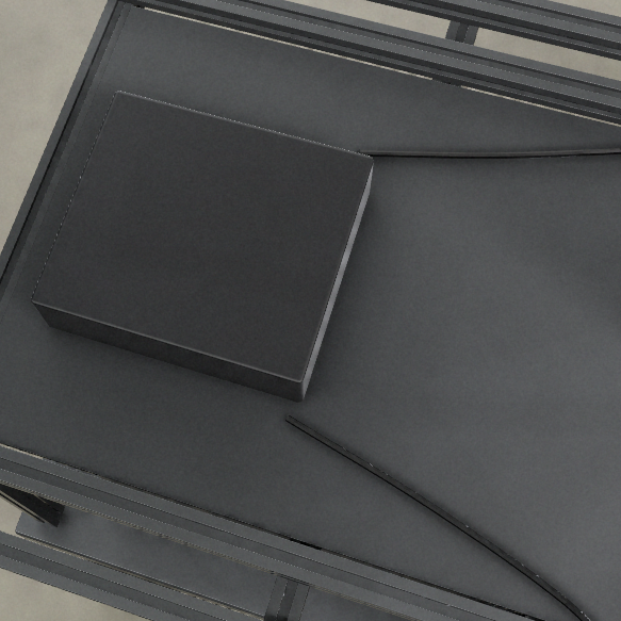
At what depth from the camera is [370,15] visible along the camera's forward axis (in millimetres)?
2021

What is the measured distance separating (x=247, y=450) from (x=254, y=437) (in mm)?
13

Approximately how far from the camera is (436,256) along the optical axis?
1066 mm

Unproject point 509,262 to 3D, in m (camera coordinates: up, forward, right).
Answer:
(0.046, 1.064, 0.190)

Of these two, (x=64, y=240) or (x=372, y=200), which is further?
(x=372, y=200)

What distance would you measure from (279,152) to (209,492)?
0.32 metres

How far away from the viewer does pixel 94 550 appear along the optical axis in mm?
1451

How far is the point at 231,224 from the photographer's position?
1.00 m

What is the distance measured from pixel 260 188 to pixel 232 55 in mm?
202

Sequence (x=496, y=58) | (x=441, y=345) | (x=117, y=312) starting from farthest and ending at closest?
(x=496, y=58) → (x=441, y=345) → (x=117, y=312)

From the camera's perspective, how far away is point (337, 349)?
1.03m

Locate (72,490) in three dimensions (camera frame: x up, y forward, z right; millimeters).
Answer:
(-163, 969, -215)

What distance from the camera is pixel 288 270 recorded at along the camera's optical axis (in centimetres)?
98.6

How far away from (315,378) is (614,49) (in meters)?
0.46

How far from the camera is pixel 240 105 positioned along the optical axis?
3.676ft

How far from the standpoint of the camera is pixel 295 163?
1.02 metres
